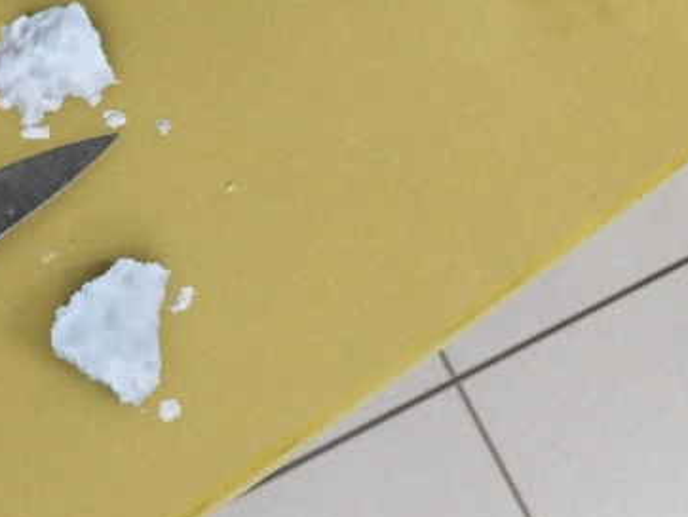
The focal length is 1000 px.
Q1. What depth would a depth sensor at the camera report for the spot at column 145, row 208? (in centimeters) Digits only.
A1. 36.3

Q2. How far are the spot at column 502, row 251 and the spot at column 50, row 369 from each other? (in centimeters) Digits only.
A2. 17.2

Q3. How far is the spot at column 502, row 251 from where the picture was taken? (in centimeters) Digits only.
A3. 38.5

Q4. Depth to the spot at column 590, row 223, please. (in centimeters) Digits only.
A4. 39.5

